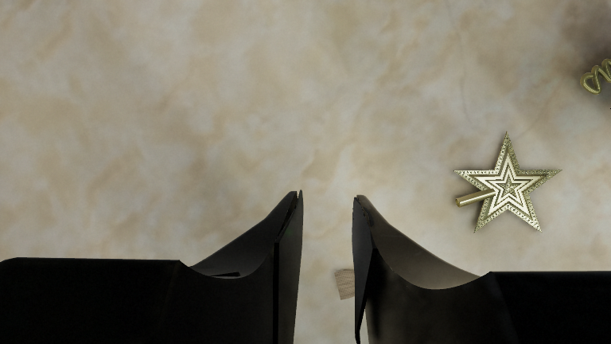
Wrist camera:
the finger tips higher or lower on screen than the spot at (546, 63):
lower
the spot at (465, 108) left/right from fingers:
right by 5in
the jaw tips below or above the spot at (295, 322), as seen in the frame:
above
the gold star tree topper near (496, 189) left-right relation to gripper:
right
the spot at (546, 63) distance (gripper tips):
11in
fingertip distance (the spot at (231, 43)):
10in
